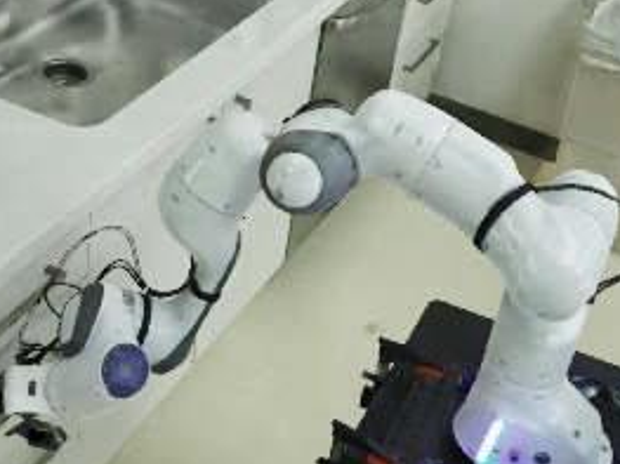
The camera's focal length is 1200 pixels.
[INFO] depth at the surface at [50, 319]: 197cm
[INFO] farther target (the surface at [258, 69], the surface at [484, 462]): the surface at [258, 69]
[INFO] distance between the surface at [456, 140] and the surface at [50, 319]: 84cm
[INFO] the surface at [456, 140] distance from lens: 142cm
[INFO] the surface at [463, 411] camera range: 163cm
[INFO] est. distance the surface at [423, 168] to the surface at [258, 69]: 99cm
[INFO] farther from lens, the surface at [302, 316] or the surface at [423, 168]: the surface at [302, 316]
